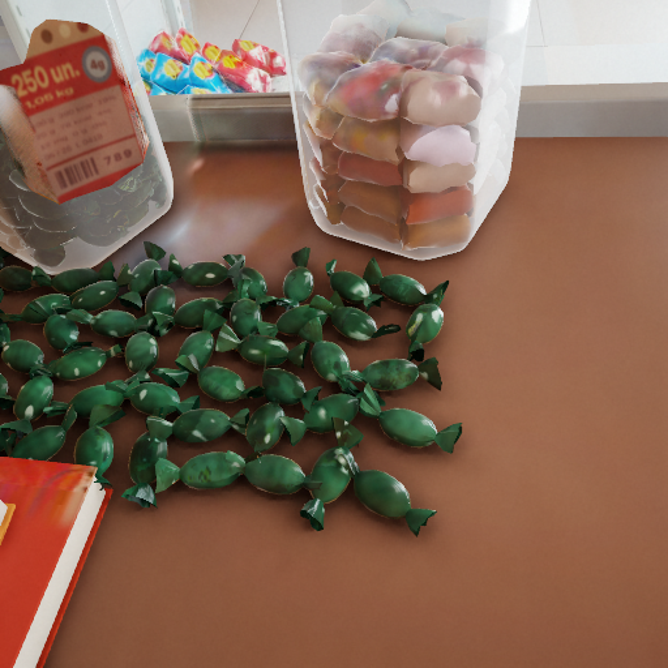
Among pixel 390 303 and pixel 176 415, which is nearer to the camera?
pixel 176 415

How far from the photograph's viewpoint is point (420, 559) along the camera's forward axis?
0.264m

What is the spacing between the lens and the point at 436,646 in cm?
24.1

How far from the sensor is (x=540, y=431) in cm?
29.8

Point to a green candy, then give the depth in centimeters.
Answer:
(68, 369), 33.6 centimeters

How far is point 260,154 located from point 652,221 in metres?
0.264

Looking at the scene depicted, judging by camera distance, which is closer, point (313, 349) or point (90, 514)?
point (90, 514)

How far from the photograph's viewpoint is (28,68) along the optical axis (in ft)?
1.035

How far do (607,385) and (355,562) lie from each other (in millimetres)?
147

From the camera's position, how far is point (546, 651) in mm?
237

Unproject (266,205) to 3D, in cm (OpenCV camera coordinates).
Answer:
(-4.4, -8.5, 43.2)

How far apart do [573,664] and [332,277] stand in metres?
0.217

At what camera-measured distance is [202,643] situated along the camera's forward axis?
0.249 metres

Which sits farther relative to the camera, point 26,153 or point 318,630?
point 26,153

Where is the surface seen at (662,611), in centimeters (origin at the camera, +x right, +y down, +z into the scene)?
(12.1, 10.3, 24.2)

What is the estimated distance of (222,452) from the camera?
29.7 cm

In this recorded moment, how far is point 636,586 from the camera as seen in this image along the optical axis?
24.9 cm
